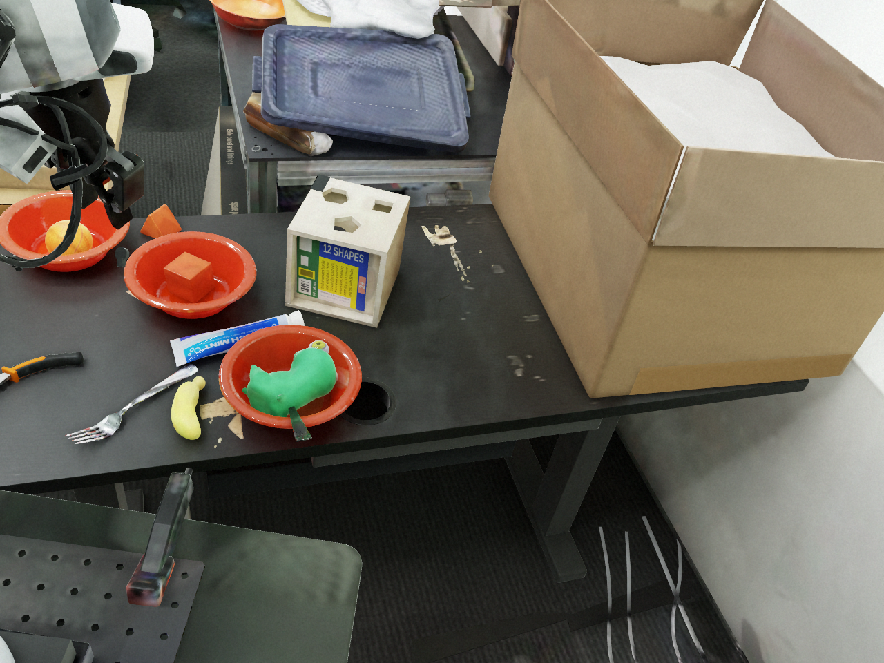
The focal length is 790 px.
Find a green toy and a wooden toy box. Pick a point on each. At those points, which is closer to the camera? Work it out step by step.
Green toy: at (307, 387), depth: about 96.4 cm
Wooden toy box: at (369, 269), depth: about 110.3 cm
Depths: 96.4 < 110.3
Answer: green toy
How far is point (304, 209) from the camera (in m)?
1.099
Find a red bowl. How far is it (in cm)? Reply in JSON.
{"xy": [233, 267], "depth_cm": 116.2}
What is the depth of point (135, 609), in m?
0.591
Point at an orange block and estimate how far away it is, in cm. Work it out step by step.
Position in the image: (187, 274)
Edge pixels: (165, 266), (213, 287)
Apparent span = sqrt((213 - 165)^2 + (287 - 266)^2) = 52 px
Actual span: about 7.5 cm
Depth = focal length * actual span / apparent span = 790 * 7.5 / 52 = 113.9 cm
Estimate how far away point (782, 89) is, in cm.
129.4
